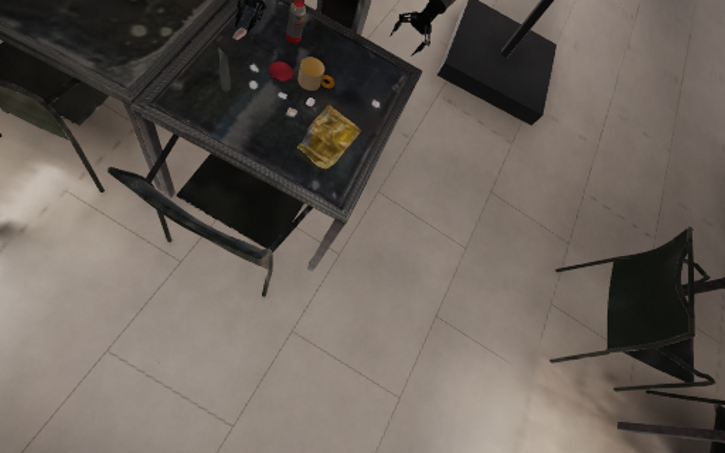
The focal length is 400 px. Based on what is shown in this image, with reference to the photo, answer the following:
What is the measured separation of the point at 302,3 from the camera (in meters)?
1.452

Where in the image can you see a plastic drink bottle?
[296,16]

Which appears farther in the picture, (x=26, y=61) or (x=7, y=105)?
(x=26, y=61)

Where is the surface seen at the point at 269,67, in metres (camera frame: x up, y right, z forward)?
(0.607, -0.353, 1.528)

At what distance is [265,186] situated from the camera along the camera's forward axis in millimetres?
1637

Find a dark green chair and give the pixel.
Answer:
[677,289]

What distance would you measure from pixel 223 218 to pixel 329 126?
1.775 ft

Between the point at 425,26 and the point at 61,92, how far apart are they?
1244mm

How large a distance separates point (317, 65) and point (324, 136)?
0.951ft

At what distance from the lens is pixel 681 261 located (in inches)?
64.44

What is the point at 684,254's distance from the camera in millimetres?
1641

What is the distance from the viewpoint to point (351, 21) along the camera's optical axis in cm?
174.7

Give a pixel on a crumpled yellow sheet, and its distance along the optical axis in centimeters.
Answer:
(334,136), 148.7 centimeters

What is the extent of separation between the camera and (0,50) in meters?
1.540

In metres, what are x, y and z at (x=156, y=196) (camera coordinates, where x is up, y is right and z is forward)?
(0.091, -0.613, 1.193)

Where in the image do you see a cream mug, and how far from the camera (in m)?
(312, 64), 1.528 m

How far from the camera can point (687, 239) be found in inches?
65.38

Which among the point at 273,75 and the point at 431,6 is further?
the point at 273,75

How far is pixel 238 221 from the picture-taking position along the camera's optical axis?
156.3 cm

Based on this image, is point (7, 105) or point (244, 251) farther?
point (7, 105)

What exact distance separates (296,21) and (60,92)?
0.842m
